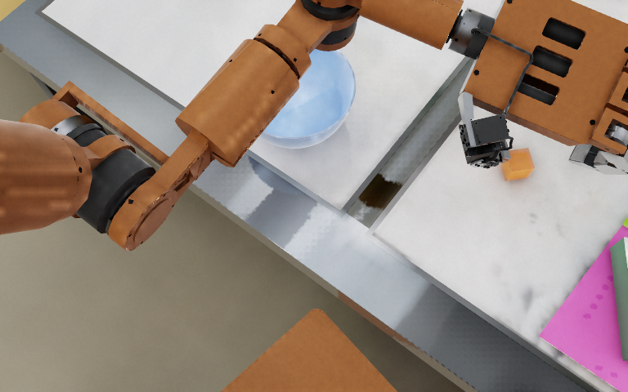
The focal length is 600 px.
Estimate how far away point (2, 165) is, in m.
0.37
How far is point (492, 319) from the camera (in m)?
0.67
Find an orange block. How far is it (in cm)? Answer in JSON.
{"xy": [518, 162], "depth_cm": 71.7}
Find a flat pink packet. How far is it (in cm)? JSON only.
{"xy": [594, 338], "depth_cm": 65.5}
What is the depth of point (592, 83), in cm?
54.9
